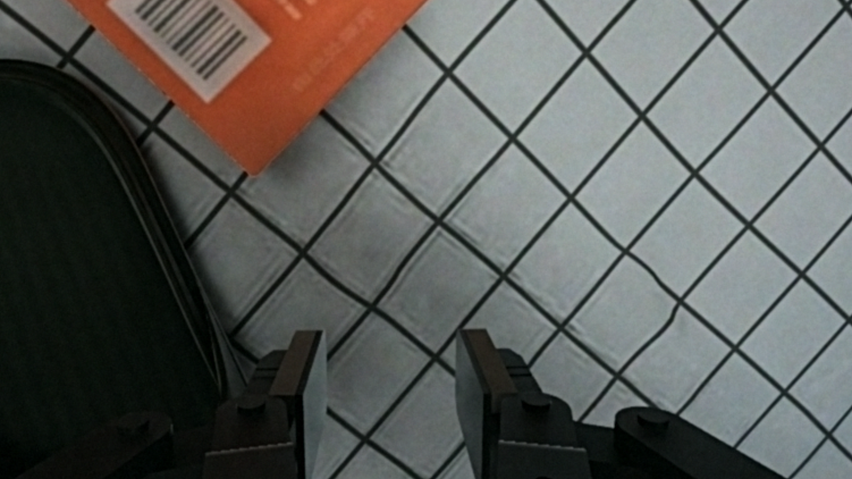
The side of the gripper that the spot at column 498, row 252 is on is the right.
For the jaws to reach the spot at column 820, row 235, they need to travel 20cm right, 0cm up and 15cm forward.
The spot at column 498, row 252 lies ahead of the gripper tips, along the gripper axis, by 12cm.
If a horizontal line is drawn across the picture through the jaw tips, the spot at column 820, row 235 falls above it.
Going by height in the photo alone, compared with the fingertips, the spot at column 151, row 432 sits lower.
